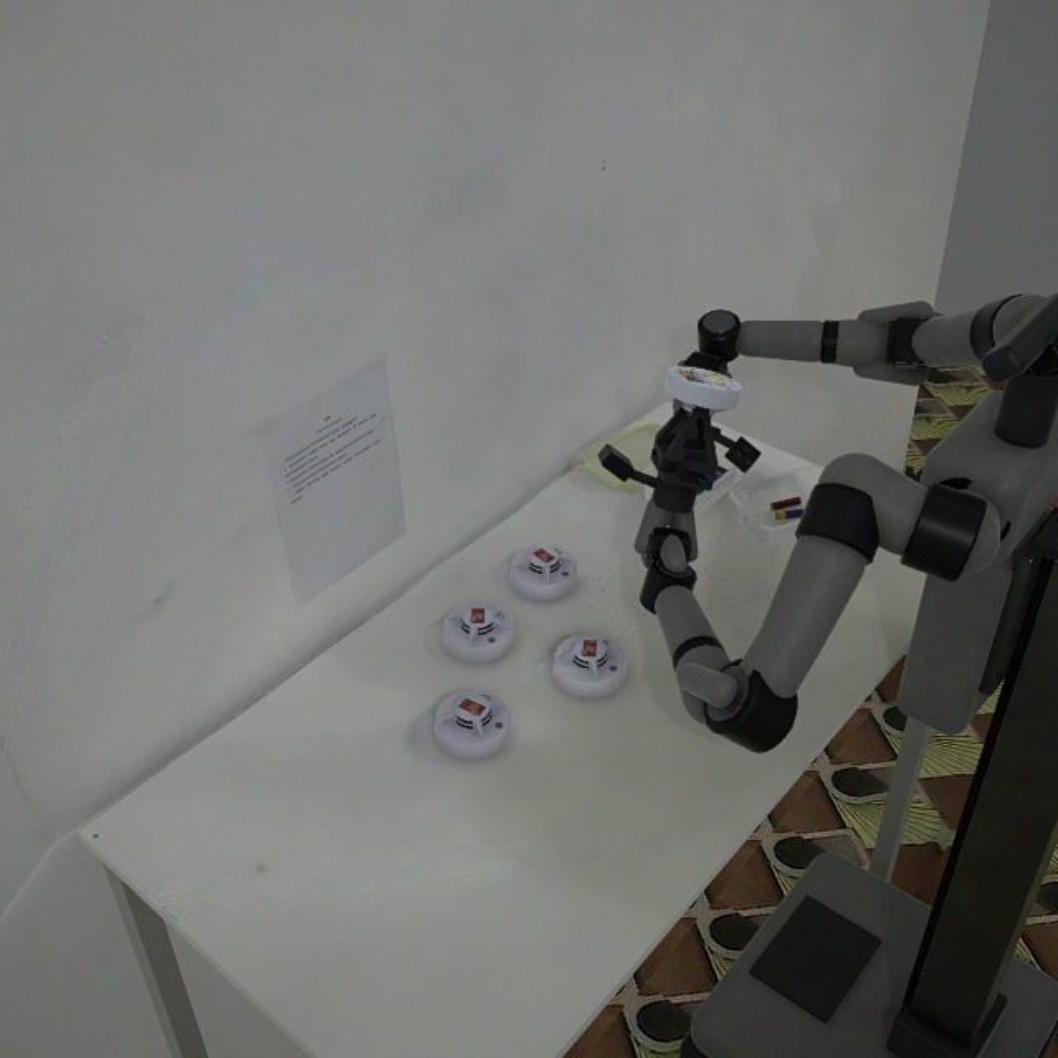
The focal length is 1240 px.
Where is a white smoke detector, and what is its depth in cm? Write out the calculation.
Location: (587, 668)
Endpoints: (554, 665), (624, 665)
Span in pixels = 624 − 554 = 70 px
True span ≈ 9.2 cm
Distance = focal length × true span / span in pixels = 1240 × 9.2 / 70 = 163.0 cm
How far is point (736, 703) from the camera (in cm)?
131.0
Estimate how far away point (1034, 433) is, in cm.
136.0
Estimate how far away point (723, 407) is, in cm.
154.9
